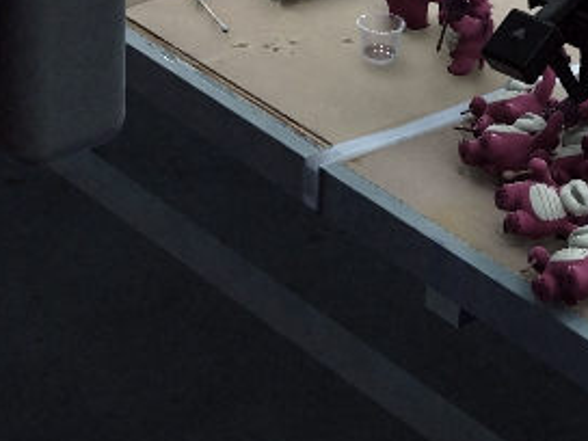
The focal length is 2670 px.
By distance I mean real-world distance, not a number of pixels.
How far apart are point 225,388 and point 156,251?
0.977 feet

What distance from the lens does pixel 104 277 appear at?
3227 millimetres

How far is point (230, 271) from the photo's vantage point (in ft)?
9.366

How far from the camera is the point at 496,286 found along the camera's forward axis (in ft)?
6.154

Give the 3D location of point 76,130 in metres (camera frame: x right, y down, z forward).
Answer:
(-0.143, -0.059, 1.755)

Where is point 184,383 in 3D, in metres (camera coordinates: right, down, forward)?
(-0.125, 0.186, 3.046)

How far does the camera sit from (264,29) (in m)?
2.175

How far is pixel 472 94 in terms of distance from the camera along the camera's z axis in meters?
2.096

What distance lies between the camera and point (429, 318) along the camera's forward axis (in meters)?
3.181

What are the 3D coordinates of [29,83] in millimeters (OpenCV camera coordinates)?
(-171, -88, 1715)

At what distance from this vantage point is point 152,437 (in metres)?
2.956

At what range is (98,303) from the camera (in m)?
3.178

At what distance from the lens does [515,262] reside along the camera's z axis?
189.5 centimetres
